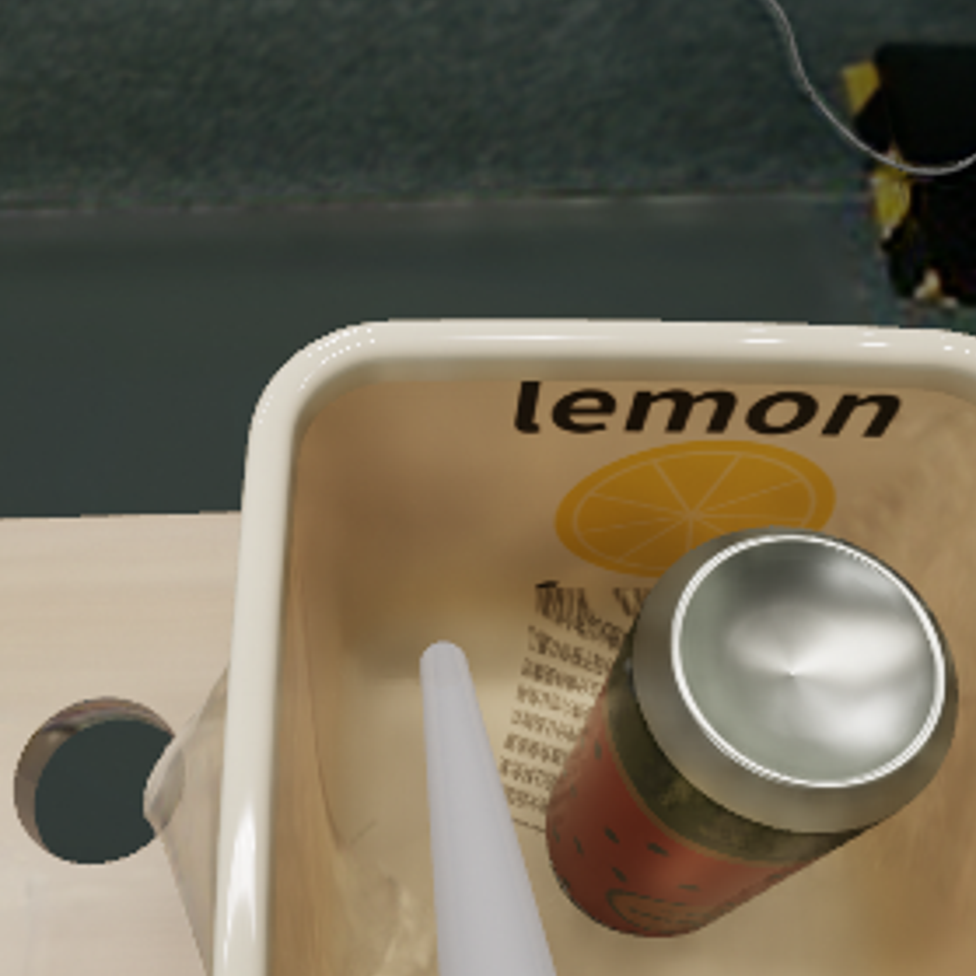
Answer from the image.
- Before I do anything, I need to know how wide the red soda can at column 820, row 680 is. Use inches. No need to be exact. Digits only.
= 2
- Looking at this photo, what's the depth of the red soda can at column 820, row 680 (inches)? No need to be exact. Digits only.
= 8
